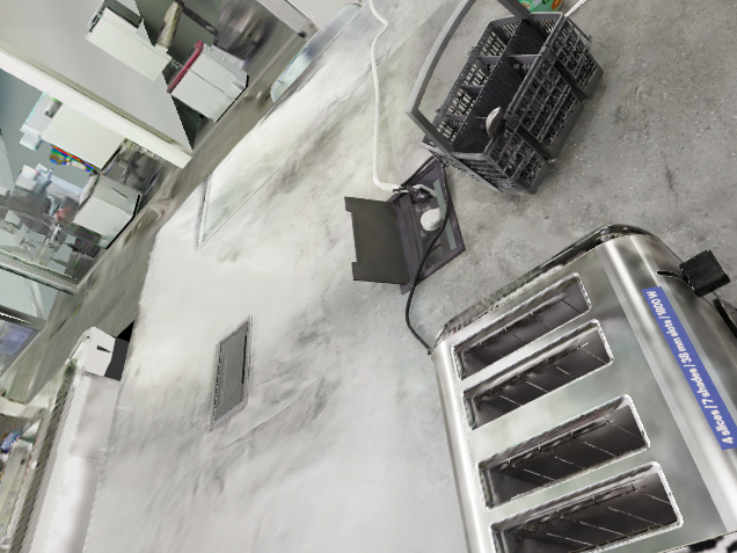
Query: For this image, determine the depth of the grey cutlery basket near (x=556, y=77). Use cm. Just the number.
Result: 75.6
Query: Can you tell me which is farther away, the surface at (x=512, y=259) or the white cable near (x=378, y=16)?
Result: white cable near (x=378, y=16)
Query: Note to self: check how much farther the surface at (x=184, y=515) is from the camera than the surface at (x=331, y=493). Use cm. Just the number.
Result: 29.2
Query: how far is it the surface at (x=299, y=503) to the grey cutlery basket near (x=556, y=77)
Use cm. Just the number.
Result: 73.5
Query: If I'm looking through this camera, how far away is the surface at (x=354, y=184) in cm? Just the number.
Result: 120.1
